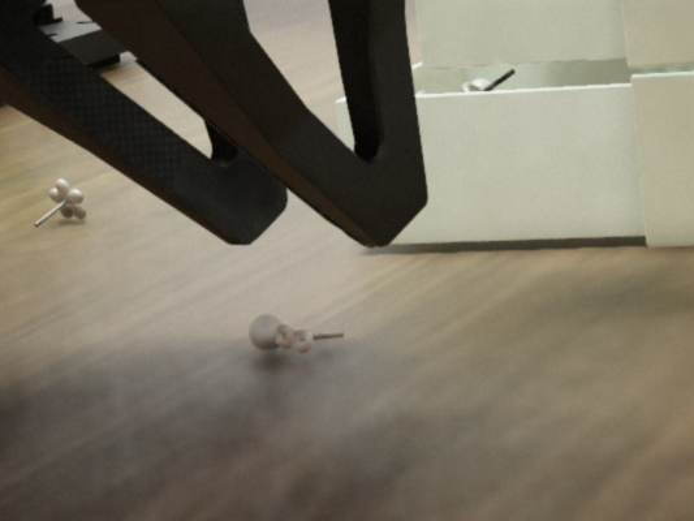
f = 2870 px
Please determine whether the flower stud earring seen at (68, 210) is closer to the camera than the pearl stud seen at (264, 326). Reply YES or NO. Answer: NO
Estimate how far from the lens the spot at pixel (194, 236) is. I need it in millimeters. Answer: The camera's distance to the spot at pixel (194, 236) comes out to 641 mm.
What is the depth value of the spot at pixel (311, 353) in millimeters? Answer: The depth of the spot at pixel (311, 353) is 514 mm.
Can you tell me whether the spot at pixel (593, 309) or the spot at pixel (99, 18) is closer to the camera? Answer: Of the spot at pixel (593, 309) and the spot at pixel (99, 18), nearest the camera position is the spot at pixel (99, 18).
How far off is the flower stud earring seen at (68, 210) from the spot at pixel (222, 395) in millimeters? Answer: A string stretched from the spot at pixel (222, 395) to the flower stud earring seen at (68, 210) would measure 195 mm.
What's the extra depth of the spot at pixel (211, 375) beyond the spot at pixel (616, 516) in millimeters? Answer: Relative to the camera, the spot at pixel (211, 375) is deeper than the spot at pixel (616, 516) by 111 mm.
distance camera the spot at pixel (222, 395)
I need it in millimeters. Answer: From where the picture was taken, the spot at pixel (222, 395) is about 491 mm away.
How far would I have to move to get from the spot at pixel (593, 309) to the pearl stud seen at (264, 326) in a straight line in millimeters? Answer: The real-world distance between the spot at pixel (593, 309) and the pearl stud seen at (264, 326) is approximately 60 mm.
